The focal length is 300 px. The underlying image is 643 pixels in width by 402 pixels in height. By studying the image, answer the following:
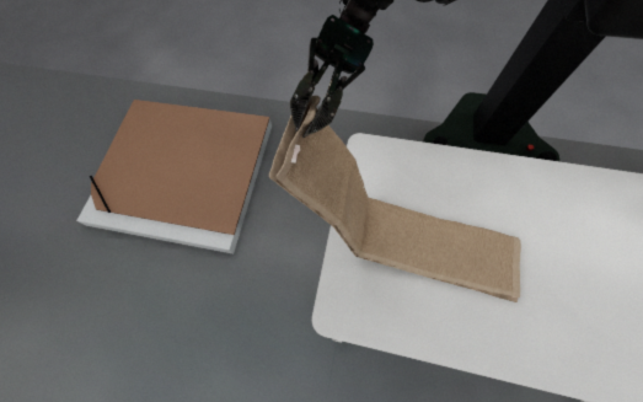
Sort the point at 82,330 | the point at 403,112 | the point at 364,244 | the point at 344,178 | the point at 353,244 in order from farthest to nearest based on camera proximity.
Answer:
the point at 403,112
the point at 82,330
the point at 364,244
the point at 353,244
the point at 344,178

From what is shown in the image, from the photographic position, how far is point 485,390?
1.36m

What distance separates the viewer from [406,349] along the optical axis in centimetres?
71.6

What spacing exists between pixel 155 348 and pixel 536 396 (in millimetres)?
1707

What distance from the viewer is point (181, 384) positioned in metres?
1.37

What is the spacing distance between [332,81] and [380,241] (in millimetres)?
446

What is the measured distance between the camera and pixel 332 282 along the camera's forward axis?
2.560 feet

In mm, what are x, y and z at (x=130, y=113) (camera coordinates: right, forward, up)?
(-1222, 1885, 561)

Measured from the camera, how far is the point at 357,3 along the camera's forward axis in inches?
16.45

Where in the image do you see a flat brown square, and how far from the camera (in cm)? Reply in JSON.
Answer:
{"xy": [169, 149], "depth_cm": 177.0}

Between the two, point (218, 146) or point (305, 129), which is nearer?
point (305, 129)

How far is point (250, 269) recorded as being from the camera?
1580 millimetres

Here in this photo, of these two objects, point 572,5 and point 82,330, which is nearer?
point 572,5

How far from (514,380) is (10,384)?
2050mm

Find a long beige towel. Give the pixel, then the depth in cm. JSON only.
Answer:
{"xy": [349, 210], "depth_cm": 66.1}

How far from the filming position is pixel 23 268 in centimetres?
159.5

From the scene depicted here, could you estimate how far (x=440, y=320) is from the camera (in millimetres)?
742

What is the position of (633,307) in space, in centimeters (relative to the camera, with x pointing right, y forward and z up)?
(72.4, 75.0, -24.7)

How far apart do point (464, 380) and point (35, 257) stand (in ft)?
7.44
